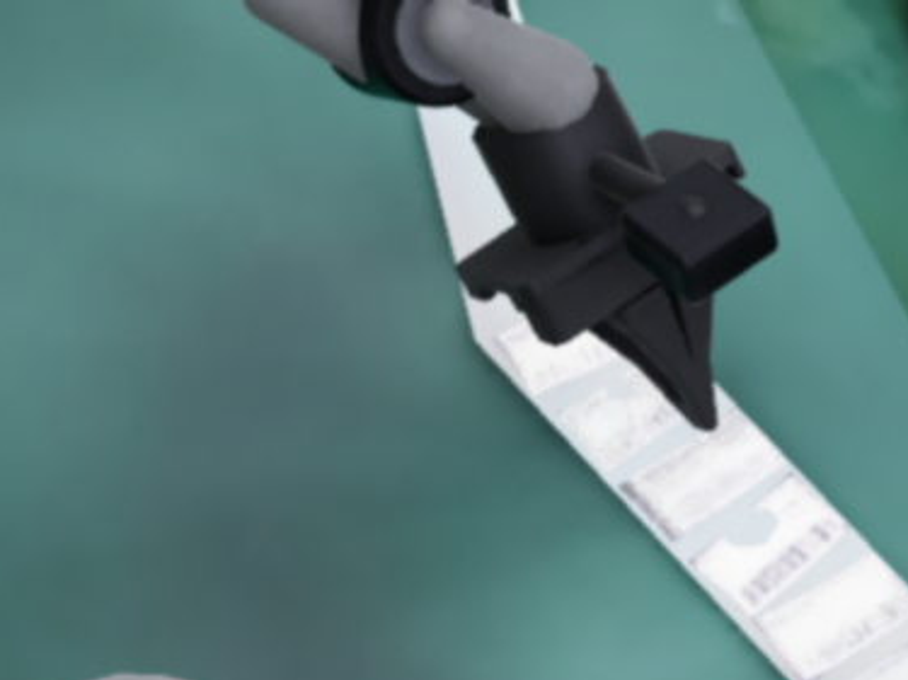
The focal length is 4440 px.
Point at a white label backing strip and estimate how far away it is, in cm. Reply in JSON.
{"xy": [739, 526], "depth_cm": 173.0}
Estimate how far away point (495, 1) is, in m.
1.618
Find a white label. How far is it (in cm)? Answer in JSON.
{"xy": [662, 497], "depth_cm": 173.4}
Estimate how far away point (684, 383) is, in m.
1.688
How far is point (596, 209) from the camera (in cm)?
164.9
